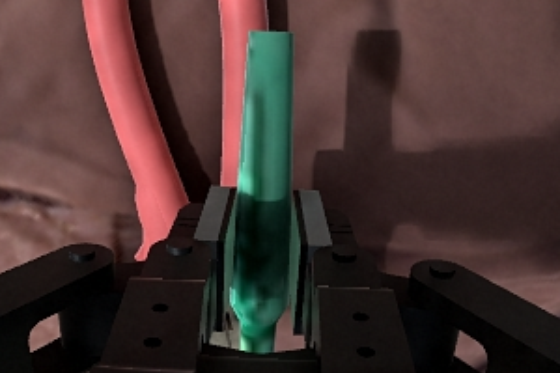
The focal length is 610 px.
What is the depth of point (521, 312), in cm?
9.4
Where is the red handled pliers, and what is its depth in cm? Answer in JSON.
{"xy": [133, 133], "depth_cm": 18.3}
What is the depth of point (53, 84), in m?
0.194
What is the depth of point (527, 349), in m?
0.084
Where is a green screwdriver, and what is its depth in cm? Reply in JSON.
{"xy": [266, 58], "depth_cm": 14.1}
